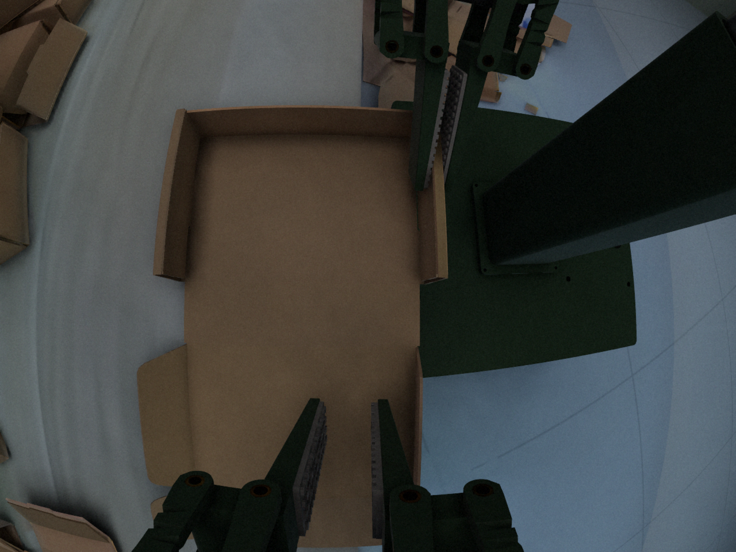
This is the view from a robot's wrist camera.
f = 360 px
Q1. Does reaching the surface at (88, 236) mean moving the hand left or right?
A1. My answer: left.

Q2. By how much, and which way, is the surface at (261, 393) off to the side of the gripper (cm)?
A2. About 5.4 centimeters left, I think.

Q3. How far is it, along the gripper's heading, from the fingertips to the surface at (88, 236) (cm)?
A3. About 4.6 centimeters along the axis.

Q4. Would the hand remain short of the surface at (261, 393) following a 2 centimeters forward move along its axis? Reply YES or NO.
A4. YES

Q5. My fingers vs the surface at (100, 499): how far apart, left to right (cm)?
A5. 18.7 centimeters left.

Q6. Ignoring left-right and up-down, how far ahead of the fingers along the gripper's axis is the surface at (100, 499) (cm)?
A6. The surface at (100, 499): 1.1 centimeters.

